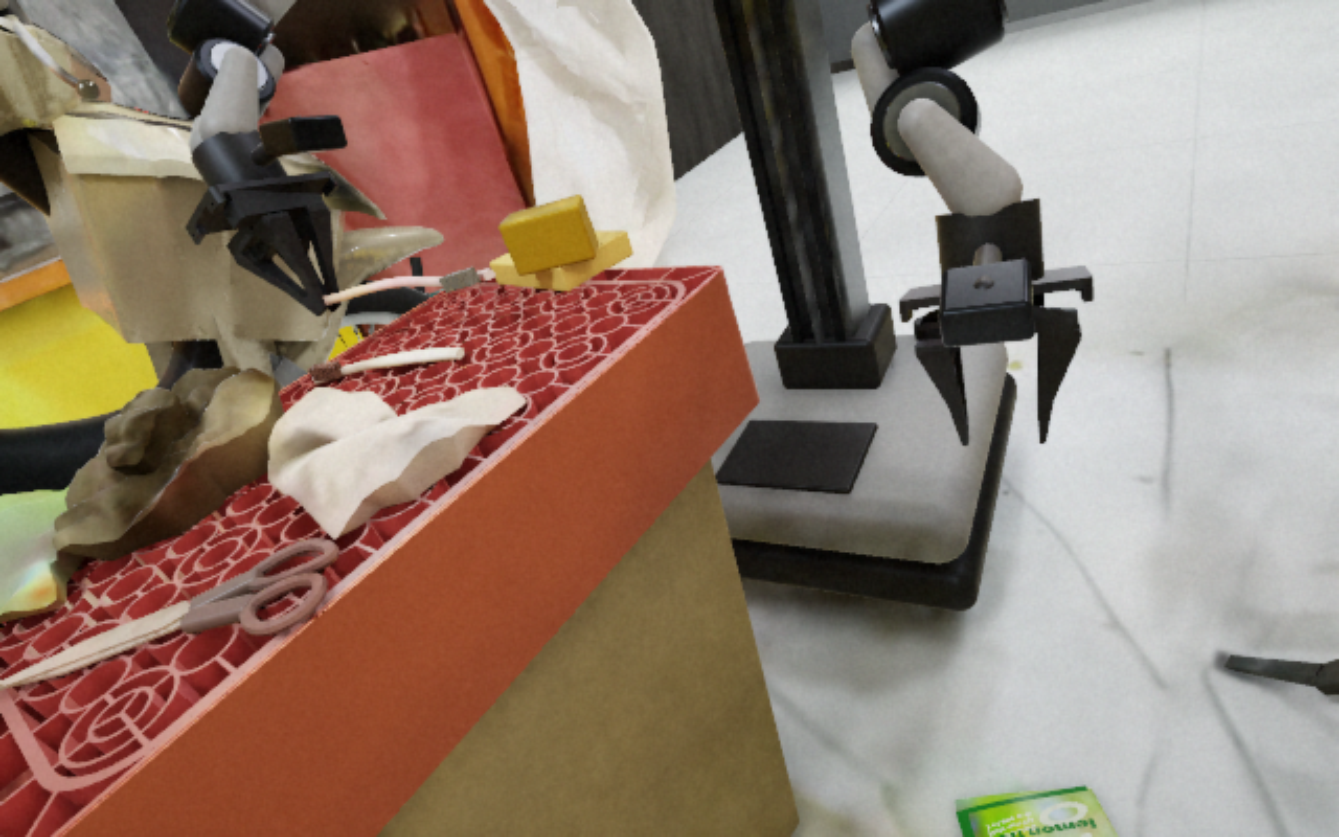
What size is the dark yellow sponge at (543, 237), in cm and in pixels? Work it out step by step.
Real size: about 6.9 cm
Endpoints: (506, 249), (591, 224)
Size in pixels = sqrt((591 - 506)^2 + (249 - 224)^2) = 89 px
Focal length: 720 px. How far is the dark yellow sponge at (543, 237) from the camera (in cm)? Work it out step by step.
Distance = focal length * real size / size in pixels = 720 * 6.9 / 89 = 55.8 cm
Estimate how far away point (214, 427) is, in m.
0.433
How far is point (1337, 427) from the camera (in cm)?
103.0
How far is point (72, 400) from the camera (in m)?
1.563
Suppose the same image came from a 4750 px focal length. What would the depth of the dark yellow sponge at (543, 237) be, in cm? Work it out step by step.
Distance = focal length * real size / size in pixels = 4750 * 6.9 / 89 = 368.3 cm
